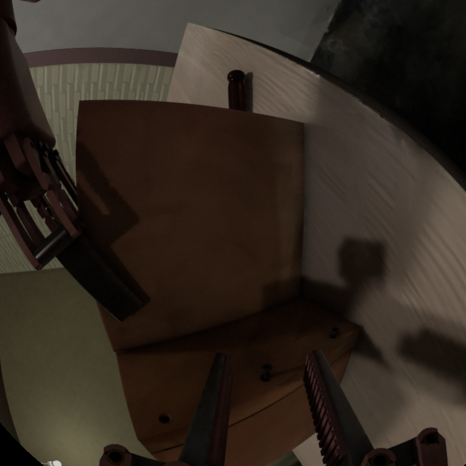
if the hand moves 67 mm straight ahead, does it still fall short of the point at (133, 305)
Return JSON.
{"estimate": false}
if the hand moves 400 mm straight ahead, does it still fall short of the screwdriver
Return JSON.
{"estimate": false}
if the hand moves 100 mm straight ahead, does it still fall short of the point at (318, 454)
Return JSON.
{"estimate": false}
